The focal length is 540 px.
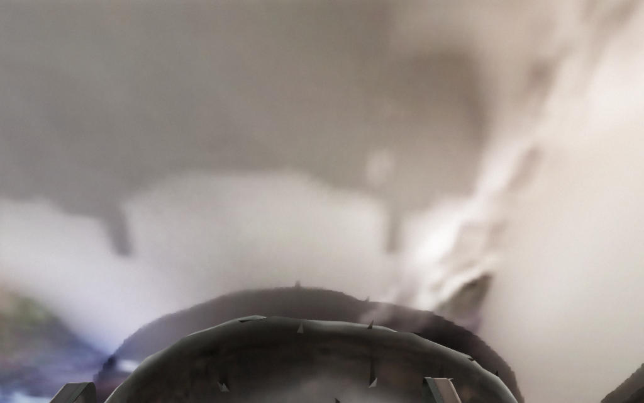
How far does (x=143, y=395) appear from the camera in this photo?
0.192 m

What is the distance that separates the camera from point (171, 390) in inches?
7.44

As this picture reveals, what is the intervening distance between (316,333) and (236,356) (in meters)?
0.029

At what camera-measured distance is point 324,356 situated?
188 mm

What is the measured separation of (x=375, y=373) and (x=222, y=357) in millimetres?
54

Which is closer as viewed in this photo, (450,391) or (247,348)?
(450,391)

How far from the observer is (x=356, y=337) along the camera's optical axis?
0.198m

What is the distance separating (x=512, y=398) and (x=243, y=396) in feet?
0.351

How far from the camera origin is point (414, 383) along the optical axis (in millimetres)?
193

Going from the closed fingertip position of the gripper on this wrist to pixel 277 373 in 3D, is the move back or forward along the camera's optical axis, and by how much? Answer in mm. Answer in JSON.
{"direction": "forward", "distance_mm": 25}

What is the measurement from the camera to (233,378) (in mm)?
185

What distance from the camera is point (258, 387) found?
0.184 meters

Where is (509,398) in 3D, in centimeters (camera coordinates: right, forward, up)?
(7.4, 21.3, -7.7)

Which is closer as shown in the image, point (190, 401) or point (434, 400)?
point (434, 400)

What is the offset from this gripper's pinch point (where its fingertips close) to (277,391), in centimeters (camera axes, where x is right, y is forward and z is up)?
(0.2, 2.5, -0.9)

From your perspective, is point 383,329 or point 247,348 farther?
point 383,329

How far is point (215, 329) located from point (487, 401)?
0.345ft

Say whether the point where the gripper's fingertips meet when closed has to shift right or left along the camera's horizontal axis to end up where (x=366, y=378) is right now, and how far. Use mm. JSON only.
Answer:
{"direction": "right", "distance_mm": 33}

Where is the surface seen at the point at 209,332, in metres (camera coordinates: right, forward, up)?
(-0.042, 0.203, -0.049)

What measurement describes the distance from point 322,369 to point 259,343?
2.4 centimetres

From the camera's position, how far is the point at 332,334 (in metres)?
0.195

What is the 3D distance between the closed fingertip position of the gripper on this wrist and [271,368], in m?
0.026

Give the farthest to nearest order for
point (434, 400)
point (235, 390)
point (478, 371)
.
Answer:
point (478, 371) → point (235, 390) → point (434, 400)

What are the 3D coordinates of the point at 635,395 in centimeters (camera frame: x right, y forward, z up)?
(14.0, 24.3, -8.6)

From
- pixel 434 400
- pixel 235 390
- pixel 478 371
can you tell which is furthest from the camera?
pixel 478 371

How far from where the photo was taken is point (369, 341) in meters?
0.200
